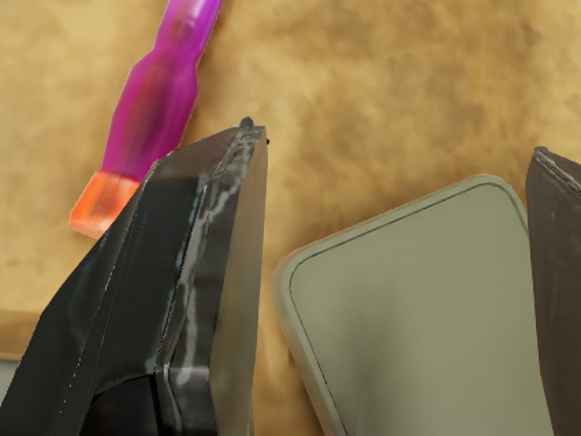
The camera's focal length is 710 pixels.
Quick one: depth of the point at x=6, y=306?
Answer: Estimated at 188 millimetres.
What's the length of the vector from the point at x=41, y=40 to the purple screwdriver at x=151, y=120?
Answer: Estimated: 45 millimetres.
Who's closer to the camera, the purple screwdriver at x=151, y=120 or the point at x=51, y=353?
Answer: The point at x=51, y=353, by the look of it.
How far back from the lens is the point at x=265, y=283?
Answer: It's 203 millimetres away.
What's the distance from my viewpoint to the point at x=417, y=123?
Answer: About 220 millimetres.
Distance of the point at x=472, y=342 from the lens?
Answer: Approximately 199 millimetres.
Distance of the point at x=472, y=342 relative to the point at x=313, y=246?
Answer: 53 millimetres or so.
